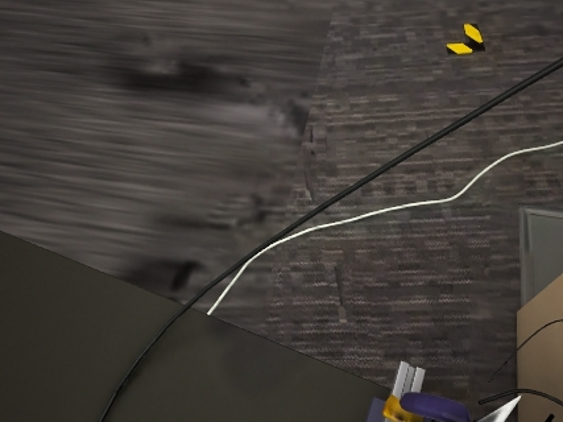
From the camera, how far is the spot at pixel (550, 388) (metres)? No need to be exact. 1.1 m.
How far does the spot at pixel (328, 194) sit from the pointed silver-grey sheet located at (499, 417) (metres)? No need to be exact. 1.2 m.
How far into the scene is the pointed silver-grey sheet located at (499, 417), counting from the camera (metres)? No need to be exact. 0.4 m.
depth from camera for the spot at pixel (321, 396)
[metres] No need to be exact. 0.5 m.
